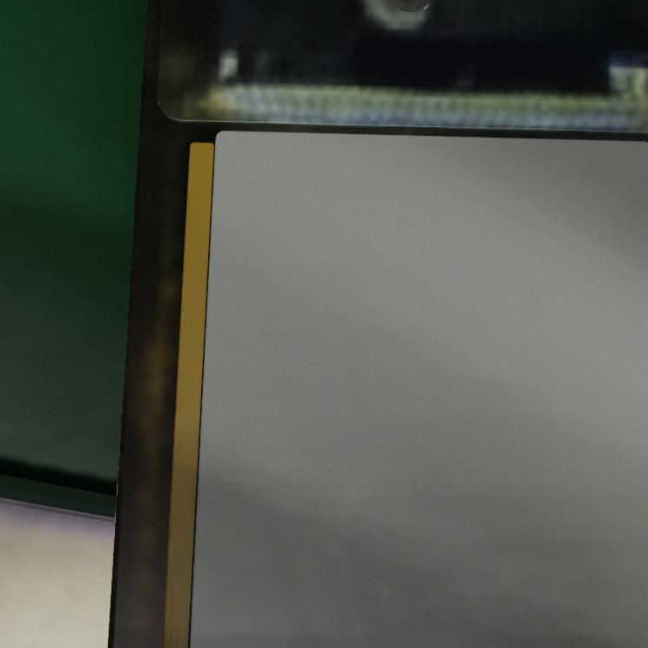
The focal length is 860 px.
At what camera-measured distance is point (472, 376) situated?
0.097 metres

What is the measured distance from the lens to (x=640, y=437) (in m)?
0.094

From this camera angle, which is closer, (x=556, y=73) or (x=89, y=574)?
(x=556, y=73)

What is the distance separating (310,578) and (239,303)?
0.107 ft

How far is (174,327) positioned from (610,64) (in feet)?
0.198

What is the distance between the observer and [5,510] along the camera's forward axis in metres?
0.170

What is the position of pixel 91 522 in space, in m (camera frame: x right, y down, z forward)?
(-0.047, 0.041, 0.177)

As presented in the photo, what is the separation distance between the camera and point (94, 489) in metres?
0.196

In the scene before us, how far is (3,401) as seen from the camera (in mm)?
187

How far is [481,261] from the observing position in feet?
0.329

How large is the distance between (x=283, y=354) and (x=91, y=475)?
0.111 metres

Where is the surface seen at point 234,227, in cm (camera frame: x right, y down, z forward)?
(-1.0, -1.1, 10.4)

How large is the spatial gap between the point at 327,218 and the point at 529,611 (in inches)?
2.00

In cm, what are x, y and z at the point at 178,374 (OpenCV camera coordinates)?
(-1.7, 0.6, 10.1)

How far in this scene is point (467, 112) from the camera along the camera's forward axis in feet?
0.342

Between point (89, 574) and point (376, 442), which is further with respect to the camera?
point (89, 574)

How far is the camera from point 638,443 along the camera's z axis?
0.094 metres

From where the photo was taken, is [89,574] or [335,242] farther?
[89,574]

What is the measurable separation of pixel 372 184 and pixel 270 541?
0.043 metres

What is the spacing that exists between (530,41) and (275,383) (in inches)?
2.01

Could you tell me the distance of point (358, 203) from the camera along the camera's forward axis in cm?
10.3
